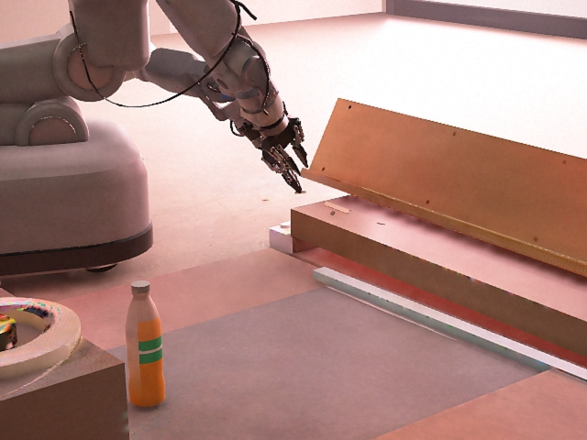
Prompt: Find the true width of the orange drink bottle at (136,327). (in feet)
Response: 0.2 feet

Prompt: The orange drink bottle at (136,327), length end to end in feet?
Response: 0.6 feet

